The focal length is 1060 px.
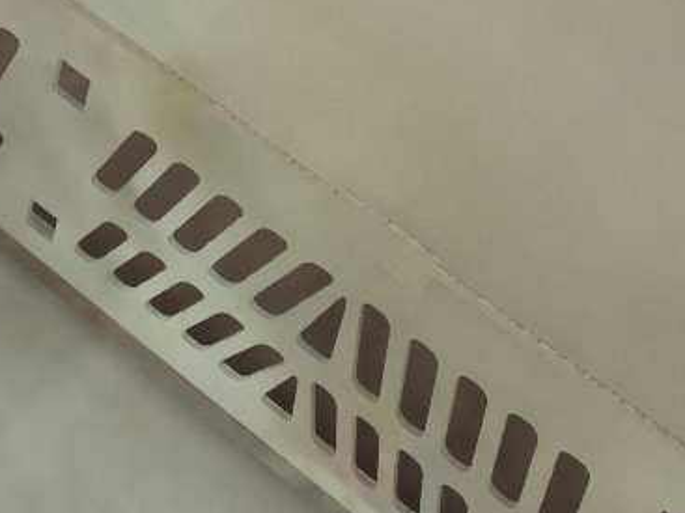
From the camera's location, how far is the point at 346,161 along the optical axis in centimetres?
19.1

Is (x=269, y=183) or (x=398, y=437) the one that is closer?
(x=269, y=183)

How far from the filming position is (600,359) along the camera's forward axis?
0.614 ft

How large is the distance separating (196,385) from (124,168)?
0.084 meters

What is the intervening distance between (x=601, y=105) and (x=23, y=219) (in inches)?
5.95

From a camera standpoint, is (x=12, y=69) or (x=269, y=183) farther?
(x=12, y=69)

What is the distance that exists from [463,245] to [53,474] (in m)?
0.114

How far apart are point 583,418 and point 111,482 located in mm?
110

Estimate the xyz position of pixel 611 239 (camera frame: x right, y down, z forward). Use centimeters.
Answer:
(4.1, -0.3, 17.2)

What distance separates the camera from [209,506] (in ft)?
0.821

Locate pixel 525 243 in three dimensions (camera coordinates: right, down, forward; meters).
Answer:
(0.030, -0.002, 0.181)

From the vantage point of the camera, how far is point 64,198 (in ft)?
0.791

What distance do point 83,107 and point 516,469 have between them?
15.5 centimetres

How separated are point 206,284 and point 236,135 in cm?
4.3

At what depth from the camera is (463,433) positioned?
298 mm

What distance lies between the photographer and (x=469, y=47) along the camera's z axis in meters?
0.164

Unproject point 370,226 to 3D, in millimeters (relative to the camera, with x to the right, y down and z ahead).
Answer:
(5, -5, 195)

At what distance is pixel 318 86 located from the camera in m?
0.184

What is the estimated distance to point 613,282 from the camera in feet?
0.579

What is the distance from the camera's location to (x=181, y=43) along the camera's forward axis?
195 mm
